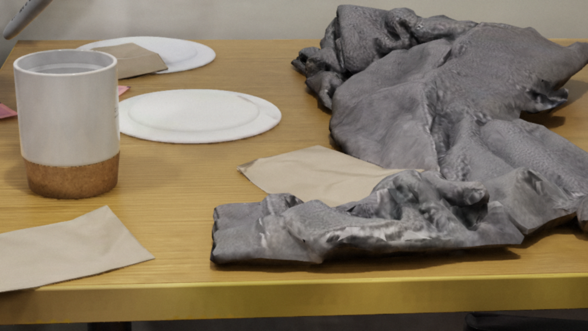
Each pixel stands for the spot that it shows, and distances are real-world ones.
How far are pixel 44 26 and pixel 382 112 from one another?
64.1 cm

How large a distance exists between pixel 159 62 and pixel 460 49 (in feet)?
1.286

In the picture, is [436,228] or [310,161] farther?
[310,161]

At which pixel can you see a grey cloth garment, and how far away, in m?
[461,115], 1.037 m

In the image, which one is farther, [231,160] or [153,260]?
[231,160]

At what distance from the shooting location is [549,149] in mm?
994

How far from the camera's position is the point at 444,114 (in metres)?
1.047

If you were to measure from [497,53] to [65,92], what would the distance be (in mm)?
487

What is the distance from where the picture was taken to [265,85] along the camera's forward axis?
1.275 metres

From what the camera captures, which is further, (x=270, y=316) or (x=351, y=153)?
(x=351, y=153)

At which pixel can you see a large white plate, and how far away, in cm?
(225, 114), 112.9 cm

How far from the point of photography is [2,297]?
0.770 m

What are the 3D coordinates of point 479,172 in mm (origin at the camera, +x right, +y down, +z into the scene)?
(164, 6, 939)

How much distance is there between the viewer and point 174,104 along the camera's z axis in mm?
1159

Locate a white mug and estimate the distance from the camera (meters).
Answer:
[83, 100], 0.896 meters

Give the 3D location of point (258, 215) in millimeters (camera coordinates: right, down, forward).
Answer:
(-29, 40, 848)

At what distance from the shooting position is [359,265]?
81.6 centimetres

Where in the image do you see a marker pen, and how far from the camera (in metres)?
[11, 32], 1.004 metres

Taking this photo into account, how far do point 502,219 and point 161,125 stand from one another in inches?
16.08

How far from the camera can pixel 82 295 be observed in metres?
0.776

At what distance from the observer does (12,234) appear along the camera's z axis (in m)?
0.852

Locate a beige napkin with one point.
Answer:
[82, 247]
